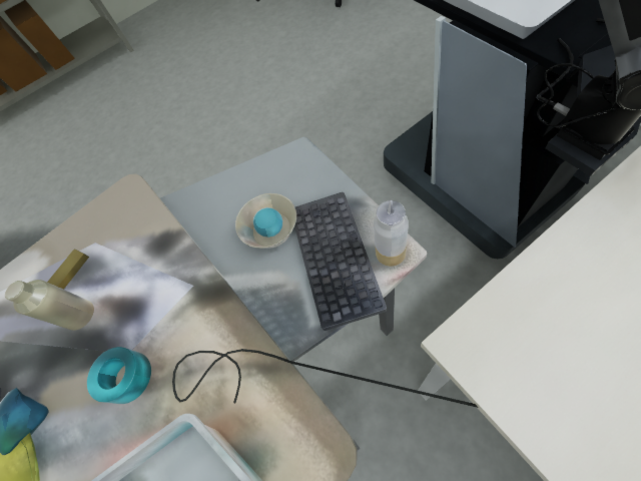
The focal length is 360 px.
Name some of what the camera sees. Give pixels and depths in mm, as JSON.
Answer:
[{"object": "ball", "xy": [270, 225], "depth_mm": 762}, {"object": "computer keyboard", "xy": [337, 282], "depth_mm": 712}, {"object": "squeeze bottle", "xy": [387, 224], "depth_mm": 601}]

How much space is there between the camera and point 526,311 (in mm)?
574

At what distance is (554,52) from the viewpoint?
0.798 metres

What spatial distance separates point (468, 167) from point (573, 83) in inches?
15.75

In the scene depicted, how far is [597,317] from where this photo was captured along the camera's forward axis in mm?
552

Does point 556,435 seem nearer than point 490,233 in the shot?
Yes

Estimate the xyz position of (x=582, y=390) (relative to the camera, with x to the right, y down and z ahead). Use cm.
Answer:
(37.4, 21.4, 51.1)

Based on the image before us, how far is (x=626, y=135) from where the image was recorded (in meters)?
0.628

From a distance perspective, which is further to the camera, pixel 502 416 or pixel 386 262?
pixel 386 262

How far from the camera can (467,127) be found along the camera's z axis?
1078 mm

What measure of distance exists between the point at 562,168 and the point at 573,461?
0.834 metres

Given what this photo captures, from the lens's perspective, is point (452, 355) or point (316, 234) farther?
point (316, 234)

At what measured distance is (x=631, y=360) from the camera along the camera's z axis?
518mm

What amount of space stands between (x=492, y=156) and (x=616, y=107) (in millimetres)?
515

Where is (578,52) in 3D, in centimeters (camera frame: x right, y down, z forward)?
(56.6, -41.2, 78.6)

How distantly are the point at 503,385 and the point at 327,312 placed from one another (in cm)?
31.4

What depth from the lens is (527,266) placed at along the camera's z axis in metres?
0.607

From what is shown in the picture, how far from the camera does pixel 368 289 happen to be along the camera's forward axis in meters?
0.696
